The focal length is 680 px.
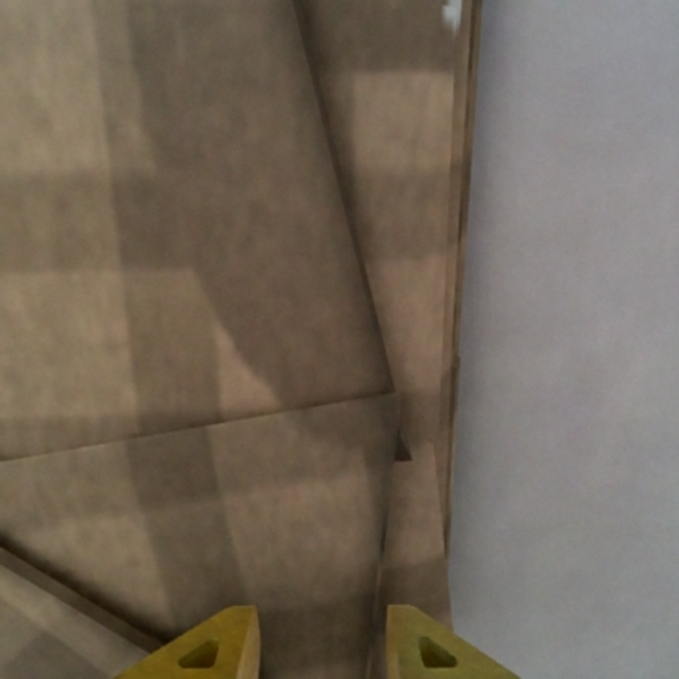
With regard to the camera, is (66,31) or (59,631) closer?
(66,31)

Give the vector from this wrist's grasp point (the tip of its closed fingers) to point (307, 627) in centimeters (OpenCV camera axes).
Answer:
(-0.4, 0.7, 1.7)

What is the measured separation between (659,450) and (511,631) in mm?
62

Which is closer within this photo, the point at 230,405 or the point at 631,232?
the point at 230,405

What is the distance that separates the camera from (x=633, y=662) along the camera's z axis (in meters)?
0.188

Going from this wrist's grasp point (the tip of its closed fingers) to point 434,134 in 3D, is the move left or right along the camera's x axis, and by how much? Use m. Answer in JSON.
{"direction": "right", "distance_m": 0.018}

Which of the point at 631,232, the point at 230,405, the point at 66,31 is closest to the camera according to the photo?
the point at 66,31

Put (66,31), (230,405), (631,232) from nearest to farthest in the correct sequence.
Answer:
(66,31)
(230,405)
(631,232)

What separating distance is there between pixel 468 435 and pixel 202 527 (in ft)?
0.219

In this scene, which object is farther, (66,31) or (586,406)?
(586,406)

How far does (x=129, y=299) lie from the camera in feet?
0.362

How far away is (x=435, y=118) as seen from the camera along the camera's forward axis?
111 mm

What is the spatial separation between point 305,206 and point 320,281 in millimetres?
13

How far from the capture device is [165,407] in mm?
117

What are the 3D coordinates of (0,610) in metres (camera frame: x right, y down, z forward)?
(-0.060, 0.048, 0.119)

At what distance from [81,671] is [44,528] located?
0.092 ft

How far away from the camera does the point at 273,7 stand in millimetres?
98

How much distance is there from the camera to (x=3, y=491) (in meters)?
0.117

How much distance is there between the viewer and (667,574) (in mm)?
179

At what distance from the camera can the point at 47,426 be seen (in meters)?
0.116

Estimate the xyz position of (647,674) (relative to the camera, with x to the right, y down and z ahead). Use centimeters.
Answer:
(8.7, 9.4, 19.1)

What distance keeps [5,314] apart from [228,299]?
3.6 cm

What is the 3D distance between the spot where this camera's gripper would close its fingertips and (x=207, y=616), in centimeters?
2.7

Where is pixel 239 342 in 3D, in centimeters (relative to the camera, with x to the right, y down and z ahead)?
(-1.7, 0.1, 11.4)

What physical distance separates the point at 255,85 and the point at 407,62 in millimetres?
25

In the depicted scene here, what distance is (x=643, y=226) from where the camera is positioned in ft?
0.476
